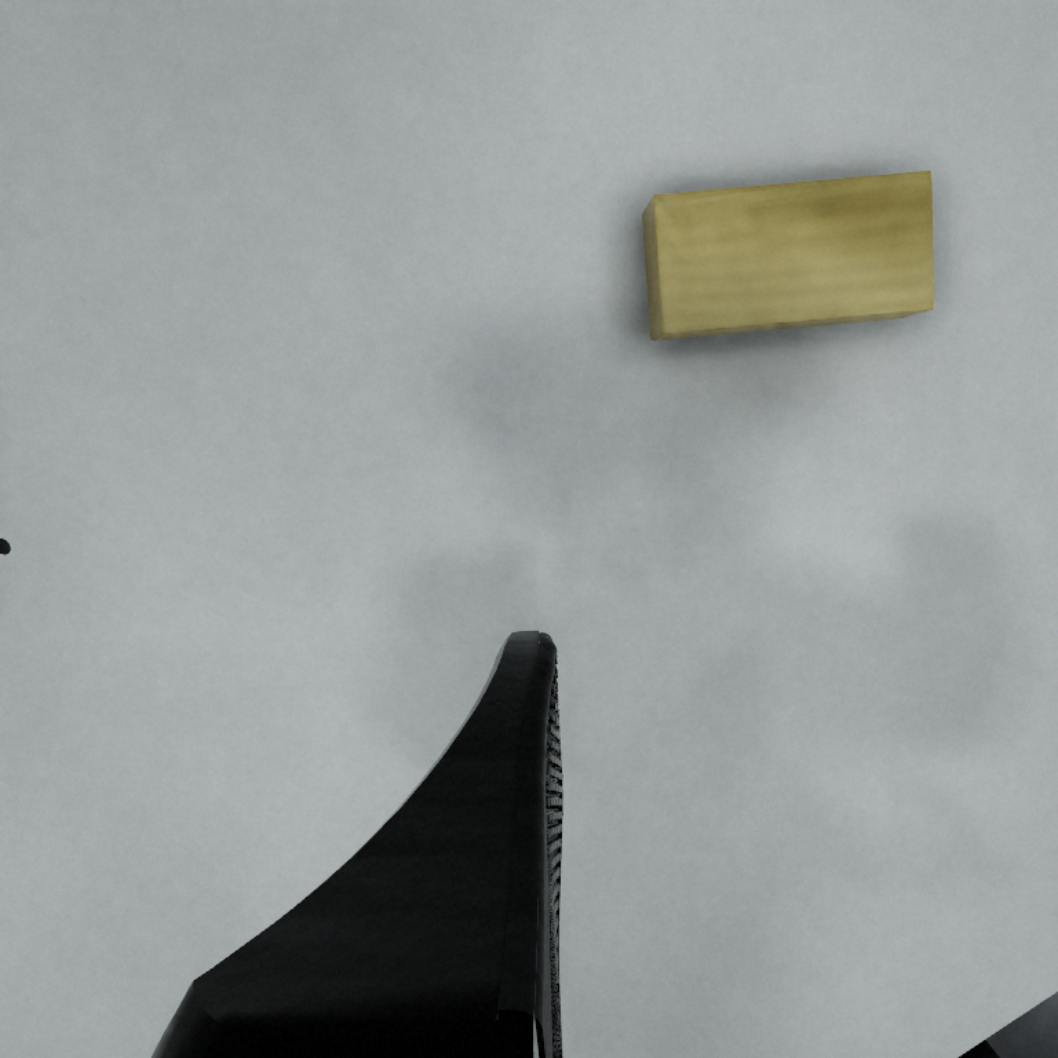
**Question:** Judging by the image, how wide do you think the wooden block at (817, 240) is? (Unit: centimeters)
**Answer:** 2.9

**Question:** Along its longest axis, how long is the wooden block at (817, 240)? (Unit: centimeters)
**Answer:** 6.0

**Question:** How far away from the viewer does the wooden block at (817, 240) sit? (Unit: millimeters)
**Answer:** 157

